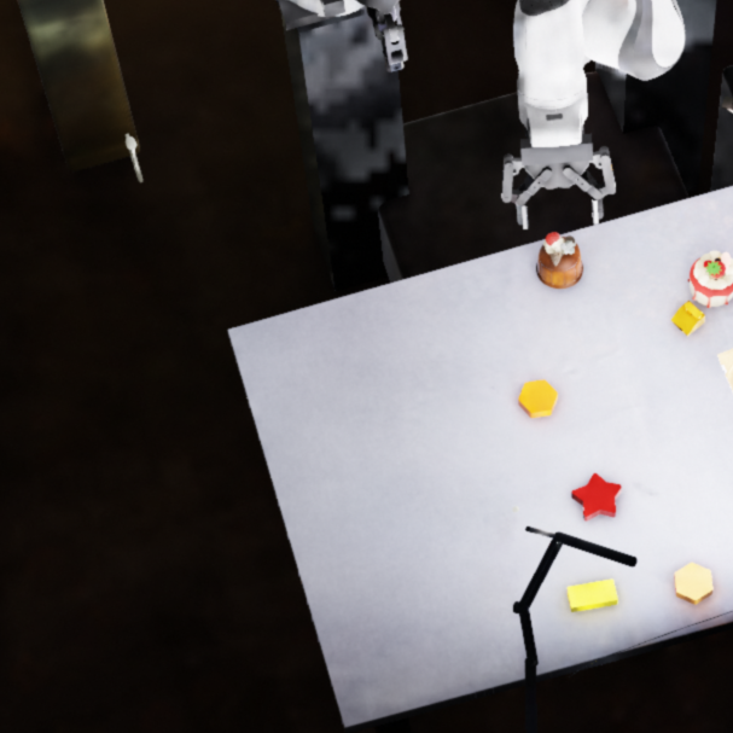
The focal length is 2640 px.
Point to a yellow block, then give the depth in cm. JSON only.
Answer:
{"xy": [591, 600], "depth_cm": 331.0}

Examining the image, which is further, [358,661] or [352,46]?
[352,46]

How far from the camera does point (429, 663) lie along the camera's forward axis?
3.299 m

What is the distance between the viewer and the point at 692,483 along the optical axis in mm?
3393

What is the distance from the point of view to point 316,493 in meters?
3.419

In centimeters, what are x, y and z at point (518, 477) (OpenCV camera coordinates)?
(19.6, 14.3, 341.2)

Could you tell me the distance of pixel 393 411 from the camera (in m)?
3.468

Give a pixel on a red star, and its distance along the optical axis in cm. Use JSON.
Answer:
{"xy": [591, 498], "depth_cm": 337.5}

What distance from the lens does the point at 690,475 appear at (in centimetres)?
339.9

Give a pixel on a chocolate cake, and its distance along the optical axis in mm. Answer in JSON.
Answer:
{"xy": [562, 252], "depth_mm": 3504}

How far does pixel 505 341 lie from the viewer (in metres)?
3.507

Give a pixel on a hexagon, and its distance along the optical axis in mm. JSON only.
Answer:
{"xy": [694, 587], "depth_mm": 3310}

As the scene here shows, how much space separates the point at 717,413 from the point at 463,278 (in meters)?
0.392

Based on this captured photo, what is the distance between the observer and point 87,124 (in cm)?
444.9

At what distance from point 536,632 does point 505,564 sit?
10.0cm

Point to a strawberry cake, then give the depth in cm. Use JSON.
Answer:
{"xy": [711, 269], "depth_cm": 346.3}

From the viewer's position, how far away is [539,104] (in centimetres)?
334.0

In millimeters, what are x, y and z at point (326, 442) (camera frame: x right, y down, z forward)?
(-52, 99, 3452)

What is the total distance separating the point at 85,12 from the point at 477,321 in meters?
1.020

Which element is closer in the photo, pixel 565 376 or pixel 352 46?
pixel 565 376

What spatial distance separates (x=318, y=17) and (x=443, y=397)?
63.3 centimetres

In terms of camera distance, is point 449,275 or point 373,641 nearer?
point 373,641
